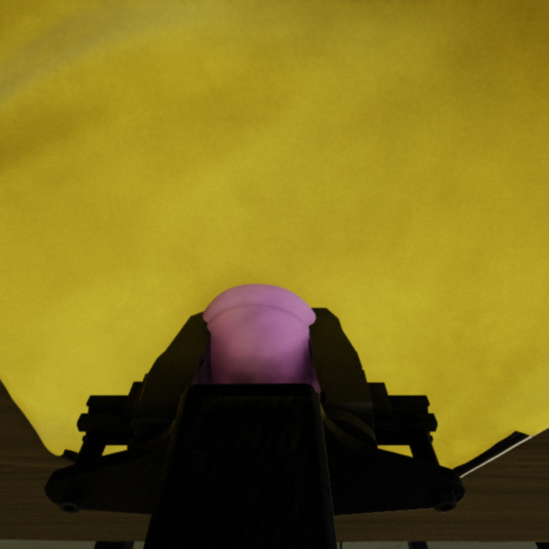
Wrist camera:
(1) What is the depth value of point (73, 429)?
Solution: 8.9 in
(2) Depth estimate for point (386, 68), please.
Solution: 5.4 in
(3) Point (15, 454) is how far from point (386, 68)?
Solution: 11.3 in
(4) Estimate the true distance between point (73, 429) and point (8, 66).
Solution: 7.1 in
(5) Which is the more faraway one, point (360, 499) or point (15, 454)?
Solution: point (15, 454)
